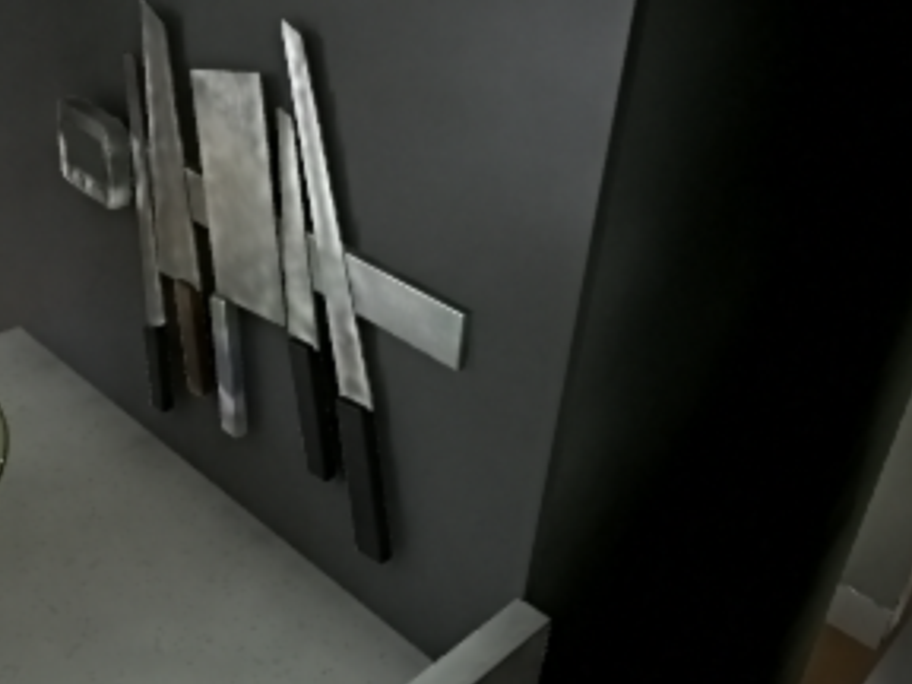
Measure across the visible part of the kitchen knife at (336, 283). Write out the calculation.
Real size ≈ 34.1 cm
Edges: (302, 35), (375, 560)
Apparent size = √((375 - 302)² + (560 - 35)²) = 530 px
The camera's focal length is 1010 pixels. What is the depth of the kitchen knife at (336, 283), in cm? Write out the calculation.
Distance from the camera = focal length × real size / apparent size = 1010 × 34.1 / 530 = 65.0 cm
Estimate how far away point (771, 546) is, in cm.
109.0
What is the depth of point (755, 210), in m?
0.677
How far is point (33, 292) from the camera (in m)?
0.981
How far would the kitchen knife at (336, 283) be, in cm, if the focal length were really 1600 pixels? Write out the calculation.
Distance from the camera = focal length × real size / apparent size = 1600 × 34.1 / 530 = 102.9 cm
